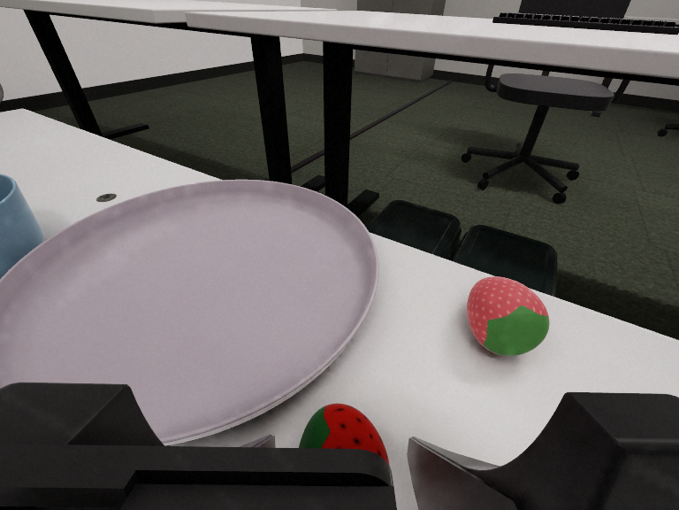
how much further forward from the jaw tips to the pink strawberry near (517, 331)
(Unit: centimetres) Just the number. 5.2
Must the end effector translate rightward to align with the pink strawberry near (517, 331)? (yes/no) yes
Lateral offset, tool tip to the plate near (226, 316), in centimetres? left 8.3
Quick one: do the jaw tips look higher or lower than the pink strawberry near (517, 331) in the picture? lower
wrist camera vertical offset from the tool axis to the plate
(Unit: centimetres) up 1.3
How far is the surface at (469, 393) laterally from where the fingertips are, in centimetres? right 7.6
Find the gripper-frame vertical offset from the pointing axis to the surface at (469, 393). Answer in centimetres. down 1.3
